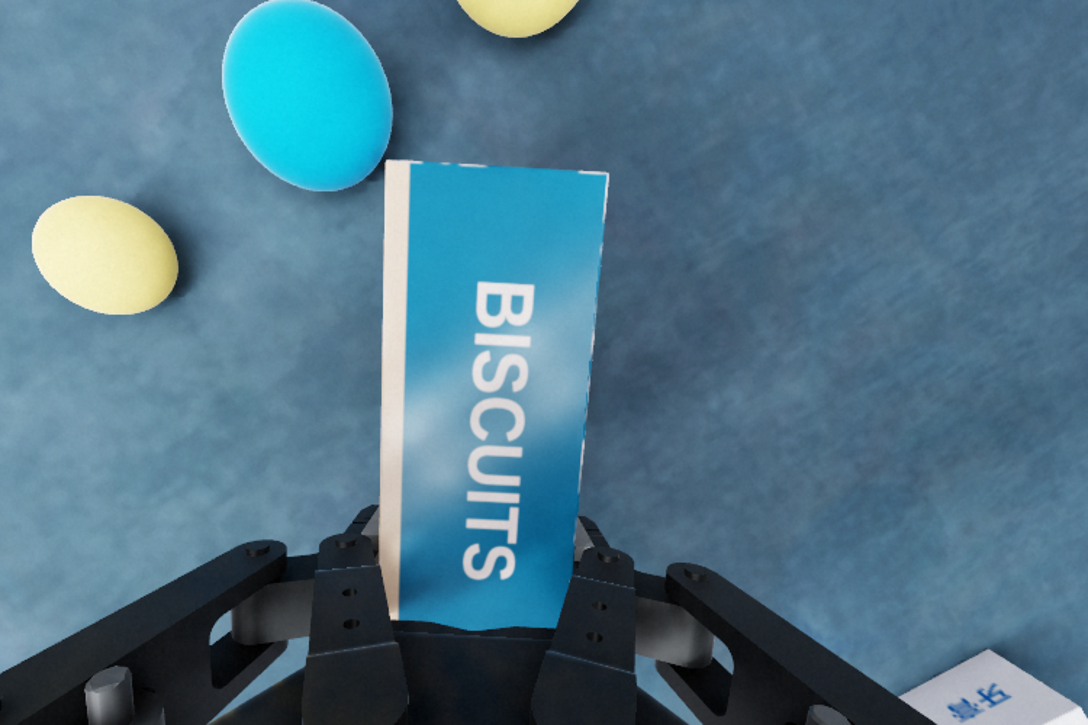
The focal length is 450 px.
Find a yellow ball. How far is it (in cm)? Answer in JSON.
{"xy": [92, 260], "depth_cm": 17.6}
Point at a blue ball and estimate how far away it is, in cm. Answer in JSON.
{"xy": [292, 68], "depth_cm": 15.0}
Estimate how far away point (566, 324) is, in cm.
10.4
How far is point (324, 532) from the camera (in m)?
0.24
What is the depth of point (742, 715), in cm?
8.1
